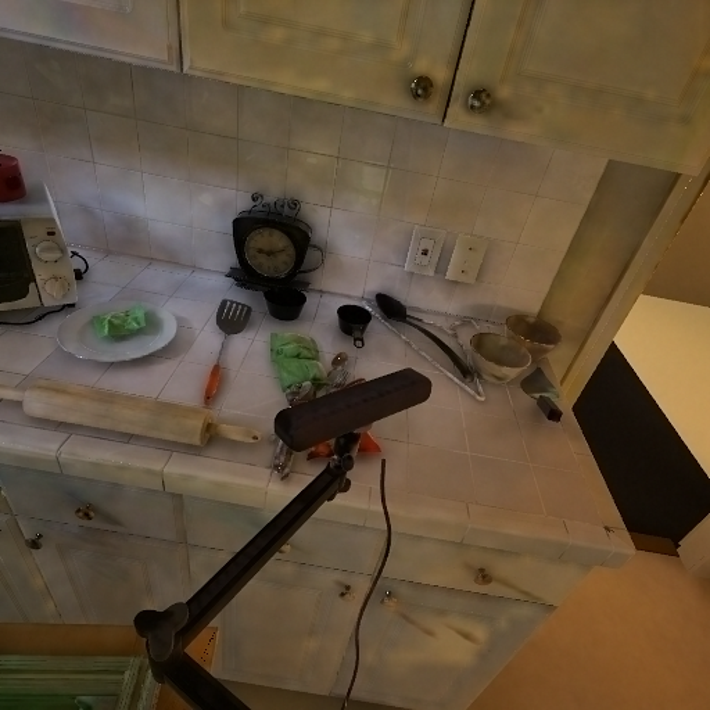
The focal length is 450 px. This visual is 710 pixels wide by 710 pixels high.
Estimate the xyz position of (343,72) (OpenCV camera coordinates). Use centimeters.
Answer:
(-1.6, -39.4, 63.0)

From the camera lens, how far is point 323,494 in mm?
469

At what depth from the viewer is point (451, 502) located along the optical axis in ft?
2.324

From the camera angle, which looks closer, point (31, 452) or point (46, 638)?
point (46, 638)

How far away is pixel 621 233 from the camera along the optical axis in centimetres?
103.6

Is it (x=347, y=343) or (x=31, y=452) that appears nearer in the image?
(x=31, y=452)

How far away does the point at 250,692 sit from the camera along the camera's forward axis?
1.222 m

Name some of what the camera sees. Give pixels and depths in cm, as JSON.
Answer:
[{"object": "wooden rolling pin", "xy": [114, 407], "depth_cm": 68.2}, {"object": "black serving spoon", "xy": [382, 300], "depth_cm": 115.7}, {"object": "black clock", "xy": [260, 243], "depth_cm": 105.3}]

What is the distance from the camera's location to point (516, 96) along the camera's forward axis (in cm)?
62.3

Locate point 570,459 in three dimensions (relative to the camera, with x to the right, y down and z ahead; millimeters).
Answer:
(398, 193, 831)

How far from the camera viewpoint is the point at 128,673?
1.697 feet

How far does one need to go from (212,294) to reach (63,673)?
0.767m

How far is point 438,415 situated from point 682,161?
0.552 meters

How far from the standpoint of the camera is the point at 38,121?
0.998m

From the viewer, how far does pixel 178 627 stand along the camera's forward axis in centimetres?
32.9

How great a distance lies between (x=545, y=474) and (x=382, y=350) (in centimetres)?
41.9

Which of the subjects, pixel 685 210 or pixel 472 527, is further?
pixel 685 210

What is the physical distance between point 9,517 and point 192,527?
1.106 feet
